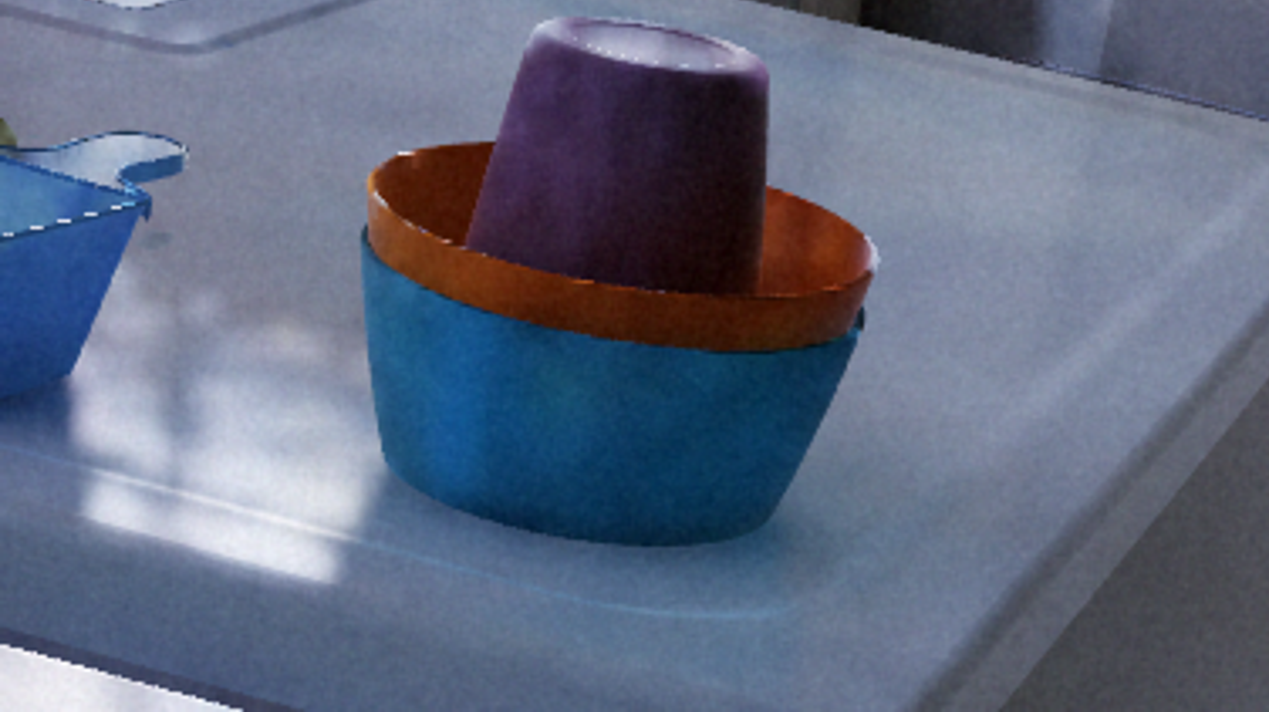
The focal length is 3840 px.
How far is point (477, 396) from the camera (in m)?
0.844
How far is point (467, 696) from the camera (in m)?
0.782
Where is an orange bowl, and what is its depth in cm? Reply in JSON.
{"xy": [808, 275], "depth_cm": 92.5}
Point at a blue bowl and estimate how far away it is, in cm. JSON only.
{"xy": [534, 453], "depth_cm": 84.5}
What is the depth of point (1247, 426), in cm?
120.7
